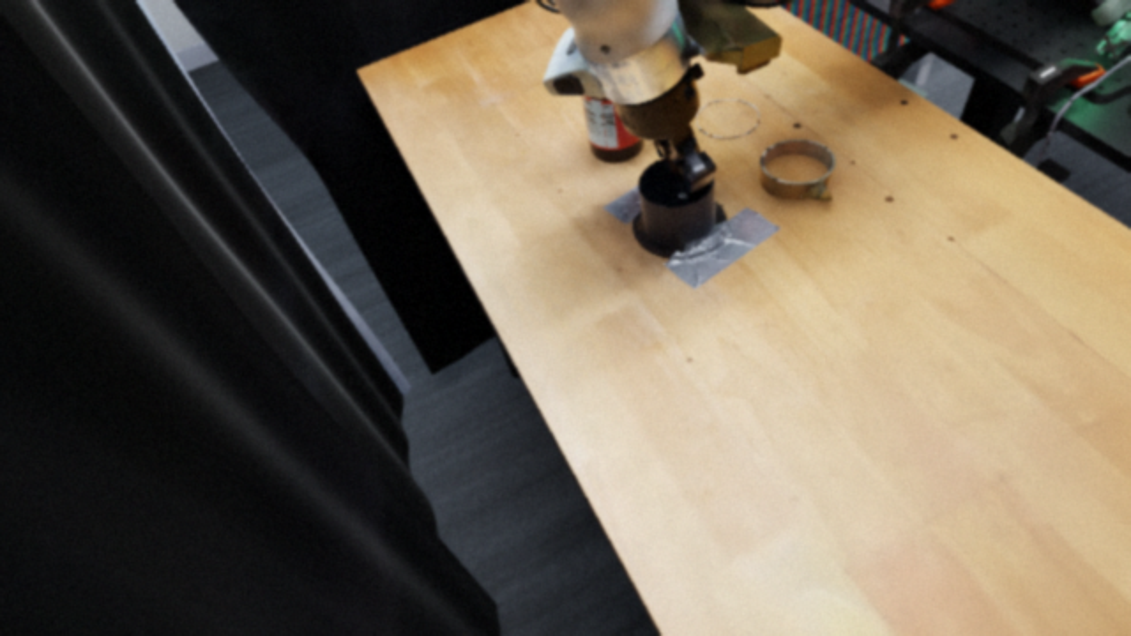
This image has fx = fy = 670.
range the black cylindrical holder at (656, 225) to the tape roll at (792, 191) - 0.161 m
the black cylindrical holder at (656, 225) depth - 0.715 m
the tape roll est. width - 0.085 m
